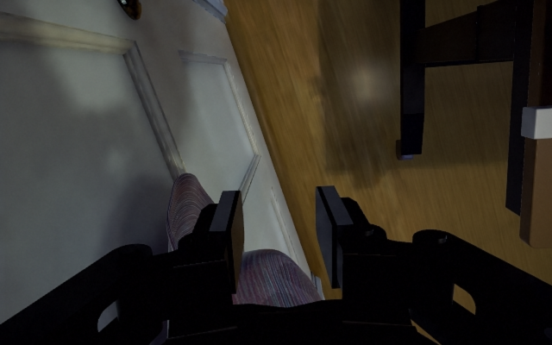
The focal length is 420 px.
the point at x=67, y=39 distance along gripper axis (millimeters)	212
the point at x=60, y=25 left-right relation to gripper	left
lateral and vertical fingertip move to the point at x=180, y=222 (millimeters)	85 left, then 101 down
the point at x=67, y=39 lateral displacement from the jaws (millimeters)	164 left
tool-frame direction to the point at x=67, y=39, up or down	up
